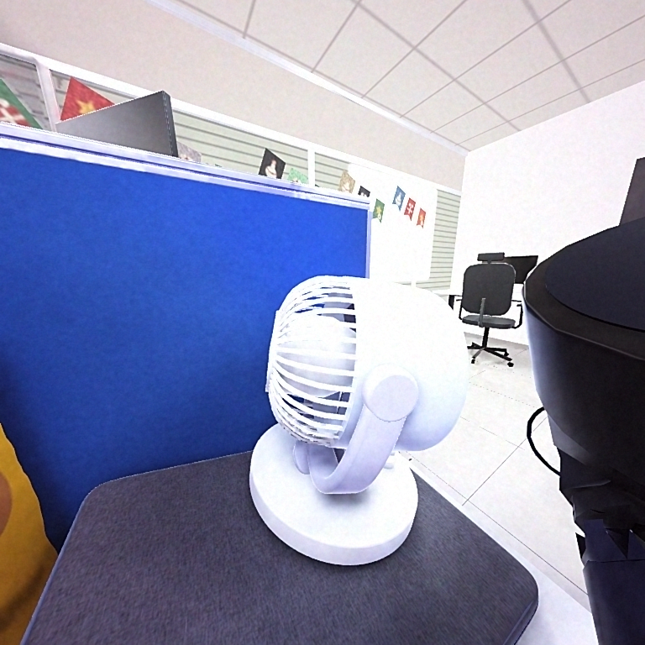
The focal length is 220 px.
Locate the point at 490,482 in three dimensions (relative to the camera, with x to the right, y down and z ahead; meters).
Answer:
(0.856, 0.817, 1.146)

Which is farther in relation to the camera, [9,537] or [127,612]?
[9,537]

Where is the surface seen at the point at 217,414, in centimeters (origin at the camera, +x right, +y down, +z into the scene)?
(-15.6, 13.6, 33.2)

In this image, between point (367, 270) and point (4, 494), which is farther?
point (367, 270)

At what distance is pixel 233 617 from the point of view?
168 mm

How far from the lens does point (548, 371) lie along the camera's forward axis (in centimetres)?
6.1

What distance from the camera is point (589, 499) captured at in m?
0.075

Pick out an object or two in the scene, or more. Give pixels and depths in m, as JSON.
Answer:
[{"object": "white fan", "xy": [359, 500], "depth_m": 0.246}]

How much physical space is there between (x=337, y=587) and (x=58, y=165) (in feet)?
1.504

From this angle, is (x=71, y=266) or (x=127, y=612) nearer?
(x=127, y=612)

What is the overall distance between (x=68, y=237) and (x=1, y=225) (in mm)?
41

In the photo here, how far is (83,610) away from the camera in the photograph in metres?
0.159

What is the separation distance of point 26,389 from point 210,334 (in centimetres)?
17.4

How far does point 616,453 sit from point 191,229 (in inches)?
13.75

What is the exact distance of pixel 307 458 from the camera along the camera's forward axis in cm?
27.6

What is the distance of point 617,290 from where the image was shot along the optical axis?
5.0cm

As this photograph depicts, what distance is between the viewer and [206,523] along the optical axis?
228mm

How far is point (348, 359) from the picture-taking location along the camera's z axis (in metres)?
0.235
